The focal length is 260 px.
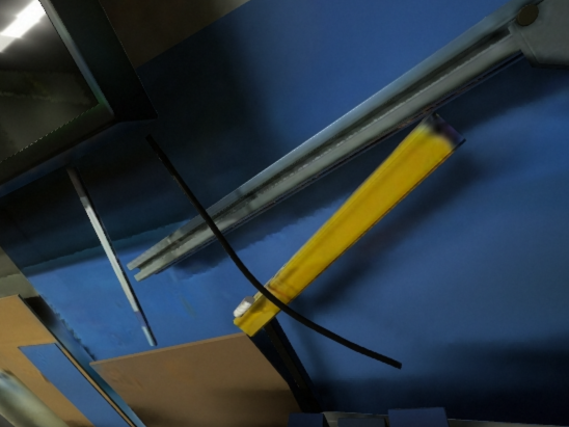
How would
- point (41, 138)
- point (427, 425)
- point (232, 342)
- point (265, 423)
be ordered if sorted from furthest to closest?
point (265, 423) → point (232, 342) → point (41, 138) → point (427, 425)

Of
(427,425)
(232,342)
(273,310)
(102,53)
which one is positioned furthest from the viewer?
(232,342)

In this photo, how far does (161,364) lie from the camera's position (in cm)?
58.3

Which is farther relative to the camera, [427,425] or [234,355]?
[234,355]

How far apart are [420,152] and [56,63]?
29.4 centimetres

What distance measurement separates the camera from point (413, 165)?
0.792 ft

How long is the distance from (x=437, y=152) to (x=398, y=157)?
0.108 feet

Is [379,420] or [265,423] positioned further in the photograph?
[265,423]

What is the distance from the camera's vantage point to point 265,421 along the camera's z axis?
57.5 centimetres

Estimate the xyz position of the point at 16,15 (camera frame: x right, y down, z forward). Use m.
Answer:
(-0.184, -0.136, 0.188)

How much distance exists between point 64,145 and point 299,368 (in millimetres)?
469

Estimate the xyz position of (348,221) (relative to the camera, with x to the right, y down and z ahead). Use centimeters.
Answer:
(6.9, 0.9, 27.7)

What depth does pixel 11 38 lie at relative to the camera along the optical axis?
0.196 m

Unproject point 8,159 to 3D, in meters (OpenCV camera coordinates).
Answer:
(-0.253, -0.050, 0.250)

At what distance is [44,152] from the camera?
235 mm

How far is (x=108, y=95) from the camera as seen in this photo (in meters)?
0.200

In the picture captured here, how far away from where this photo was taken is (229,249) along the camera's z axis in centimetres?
31.0

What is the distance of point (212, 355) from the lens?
1.712 feet

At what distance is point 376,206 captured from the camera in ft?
0.865

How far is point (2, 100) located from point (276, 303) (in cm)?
31.5

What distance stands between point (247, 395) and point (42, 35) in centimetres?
62.9

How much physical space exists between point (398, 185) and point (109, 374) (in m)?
0.811
